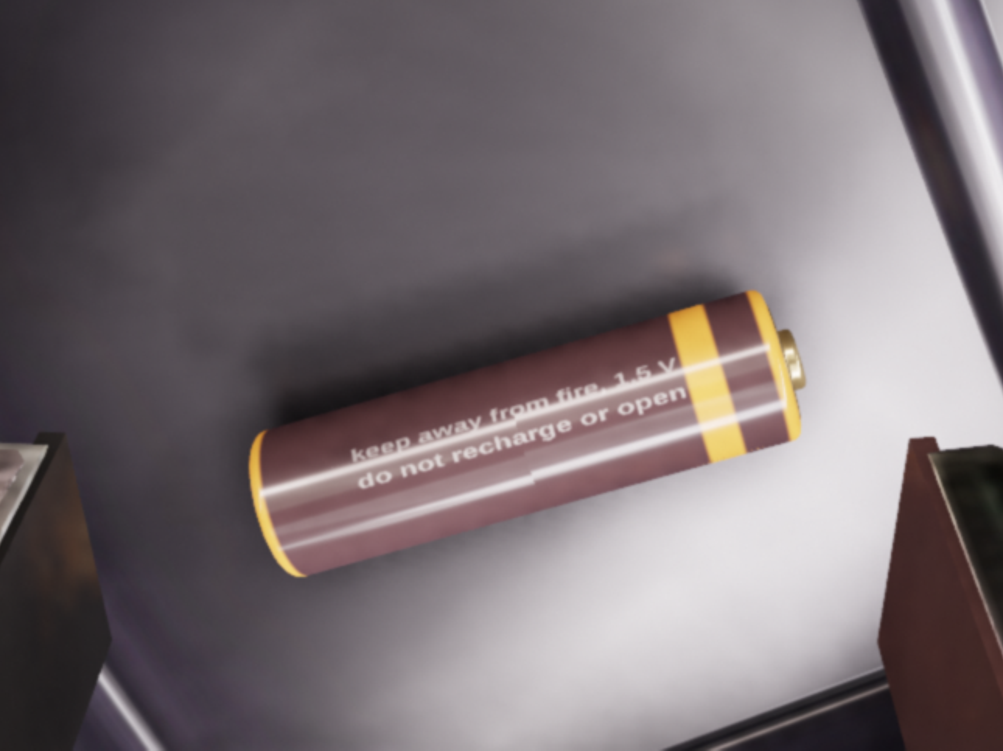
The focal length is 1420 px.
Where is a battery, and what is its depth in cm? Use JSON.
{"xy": [647, 381], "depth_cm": 12.4}
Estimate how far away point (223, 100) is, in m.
0.128
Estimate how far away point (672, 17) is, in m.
0.126
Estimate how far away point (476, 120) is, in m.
0.129
